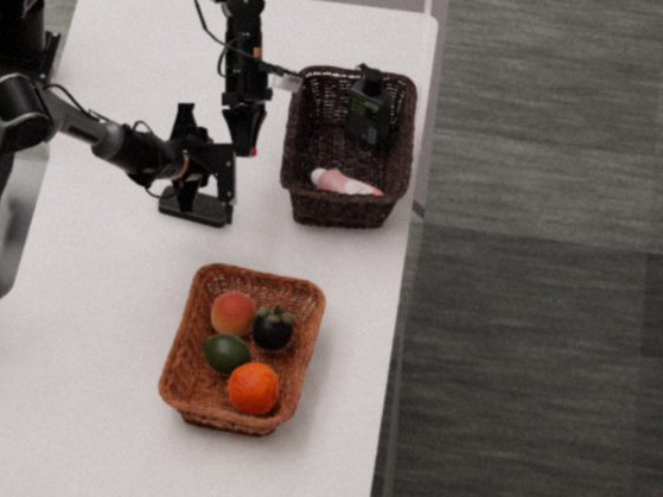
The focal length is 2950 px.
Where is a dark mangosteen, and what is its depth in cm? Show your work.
Pixel: (278, 331)
Edge pixels: (251, 327), (294, 327)
Apparent size = 294 - 251 = 43 px
Physical size ≈ 6.3 cm
Depth = focal length · physical size / apparent size = 2950 · 6.3 / 43 = 432.2 cm
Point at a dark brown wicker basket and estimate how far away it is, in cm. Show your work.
Pixel: (322, 206)
Edge pixels: (283, 139), (412, 155)
Apparent size = √((412 - 283)² + (155 - 139)²) = 130 px
Physical size ≈ 20.2 cm
Depth = focal length · physical size / apparent size = 2950 · 20.2 / 130 = 458.4 cm
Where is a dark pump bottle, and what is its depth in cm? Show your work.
Pixel: (376, 112)
Edge pixels: (348, 103), (391, 109)
Apparent size = √((391 - 348)² + (109 - 103)²) = 43 px
Physical size ≈ 6.8 cm
Depth = focal length · physical size / apparent size = 2950 · 6.8 / 43 = 466.5 cm
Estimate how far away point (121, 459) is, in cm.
424.7
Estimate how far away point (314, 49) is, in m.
4.91
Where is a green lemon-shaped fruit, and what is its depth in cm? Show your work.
Pixel: (225, 352)
Edge pixels: (207, 362), (245, 343)
Apparent size = √((245 - 207)² + (362 - 343)²) = 42 px
Physical size ≈ 6.3 cm
Depth = focal length · physical size / apparent size = 2950 · 6.3 / 42 = 442.5 cm
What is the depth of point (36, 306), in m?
4.46
